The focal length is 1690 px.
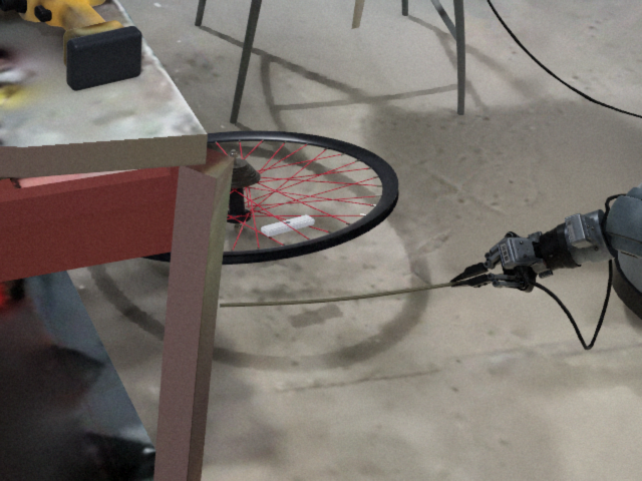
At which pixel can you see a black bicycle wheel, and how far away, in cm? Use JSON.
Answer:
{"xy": [235, 215], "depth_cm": 312.0}

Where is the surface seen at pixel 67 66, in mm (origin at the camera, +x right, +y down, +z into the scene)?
(-270, -185, 1802)

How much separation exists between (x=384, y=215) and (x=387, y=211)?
19mm

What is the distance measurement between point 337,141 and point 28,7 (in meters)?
1.47

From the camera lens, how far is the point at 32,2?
6.202ft

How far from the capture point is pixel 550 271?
8.175 feet

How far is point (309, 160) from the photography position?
3229mm

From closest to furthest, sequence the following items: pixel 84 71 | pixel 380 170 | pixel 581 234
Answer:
pixel 84 71
pixel 581 234
pixel 380 170

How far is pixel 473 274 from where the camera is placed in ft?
8.35

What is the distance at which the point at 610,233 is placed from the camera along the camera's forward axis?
8.021ft

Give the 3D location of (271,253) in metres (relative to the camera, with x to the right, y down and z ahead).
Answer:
(-0.084, 0.021, 2.862)

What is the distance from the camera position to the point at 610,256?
96.49 inches

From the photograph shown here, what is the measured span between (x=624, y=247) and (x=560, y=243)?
9.4 cm

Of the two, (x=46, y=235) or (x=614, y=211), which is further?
(x=614, y=211)

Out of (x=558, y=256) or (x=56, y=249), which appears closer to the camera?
(x=56, y=249)

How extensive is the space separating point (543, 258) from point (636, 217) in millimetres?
154

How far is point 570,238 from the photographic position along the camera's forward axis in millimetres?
2399

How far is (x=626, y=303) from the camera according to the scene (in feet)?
9.85
